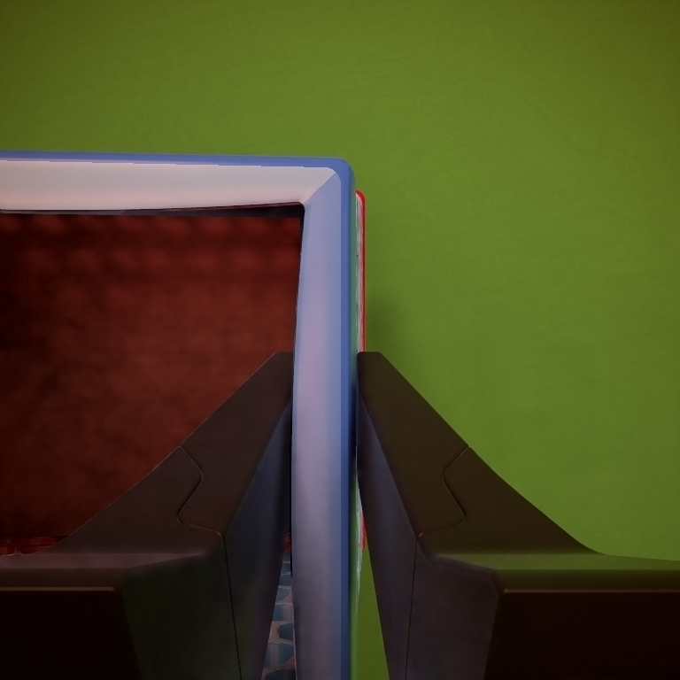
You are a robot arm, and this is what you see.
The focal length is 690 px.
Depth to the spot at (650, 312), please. 28.2 centimeters
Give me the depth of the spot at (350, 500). 9.8 centimeters
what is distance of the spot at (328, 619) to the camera 9.6 centimeters
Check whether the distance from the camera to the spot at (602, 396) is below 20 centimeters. No
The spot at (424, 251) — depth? 29.7 centimeters
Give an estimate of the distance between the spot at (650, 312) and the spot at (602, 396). 4.0 centimeters
